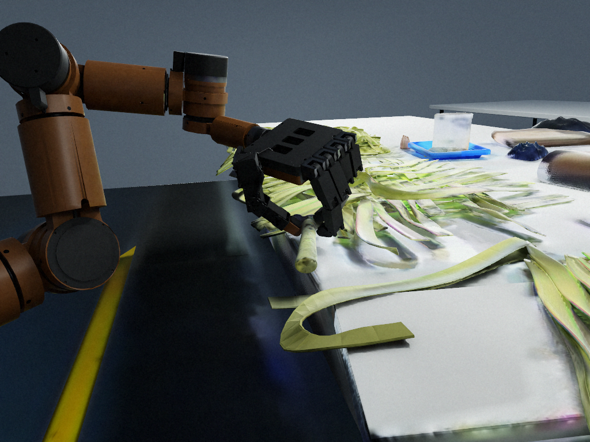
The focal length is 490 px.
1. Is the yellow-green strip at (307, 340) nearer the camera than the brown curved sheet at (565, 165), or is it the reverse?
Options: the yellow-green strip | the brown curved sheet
the yellow-green strip
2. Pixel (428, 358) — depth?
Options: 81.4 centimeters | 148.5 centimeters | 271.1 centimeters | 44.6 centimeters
44.6 centimeters
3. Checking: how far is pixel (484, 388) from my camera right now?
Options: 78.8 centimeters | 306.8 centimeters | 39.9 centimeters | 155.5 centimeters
39.9 centimeters
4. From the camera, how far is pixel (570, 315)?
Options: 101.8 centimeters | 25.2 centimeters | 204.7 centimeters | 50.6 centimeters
50.6 centimeters
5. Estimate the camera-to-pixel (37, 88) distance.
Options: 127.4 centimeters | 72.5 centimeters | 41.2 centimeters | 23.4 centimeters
72.5 centimeters
